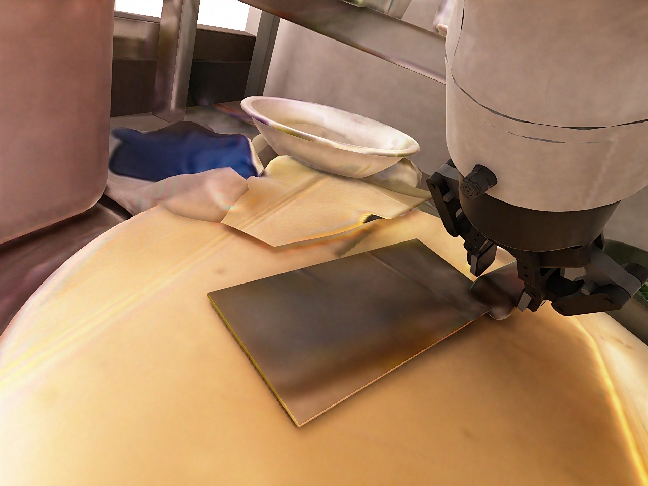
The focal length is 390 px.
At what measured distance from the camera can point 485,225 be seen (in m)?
0.196

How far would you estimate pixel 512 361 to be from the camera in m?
0.280

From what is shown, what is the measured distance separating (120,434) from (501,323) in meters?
0.278

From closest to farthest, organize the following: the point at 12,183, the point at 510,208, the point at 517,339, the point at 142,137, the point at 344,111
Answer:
the point at 510,208 → the point at 12,183 → the point at 517,339 → the point at 142,137 → the point at 344,111

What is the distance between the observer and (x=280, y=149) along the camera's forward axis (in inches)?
16.11

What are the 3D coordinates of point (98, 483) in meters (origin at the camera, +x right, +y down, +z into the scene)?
(-0.082, 0.087, 0.141)

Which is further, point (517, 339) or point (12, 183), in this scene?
point (517, 339)

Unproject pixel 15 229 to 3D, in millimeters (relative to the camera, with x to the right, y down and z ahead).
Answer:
(-209, -9, 264)

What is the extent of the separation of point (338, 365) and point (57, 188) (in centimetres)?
23.3

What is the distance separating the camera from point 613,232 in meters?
0.702

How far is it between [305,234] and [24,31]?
21.0 cm

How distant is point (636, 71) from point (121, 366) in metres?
0.218

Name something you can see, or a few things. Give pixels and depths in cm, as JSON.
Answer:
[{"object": "cleaver", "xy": [326, 307], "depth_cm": 25.1}, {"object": "flat beige sheet", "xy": [295, 215], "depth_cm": 32.8}, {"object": "white bowl", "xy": [380, 148], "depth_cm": 50.2}]

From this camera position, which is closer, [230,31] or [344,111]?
[344,111]

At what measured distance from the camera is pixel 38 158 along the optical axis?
25.3cm

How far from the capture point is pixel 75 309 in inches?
7.83

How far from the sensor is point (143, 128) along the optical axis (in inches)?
20.73

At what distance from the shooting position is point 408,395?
8.74 inches
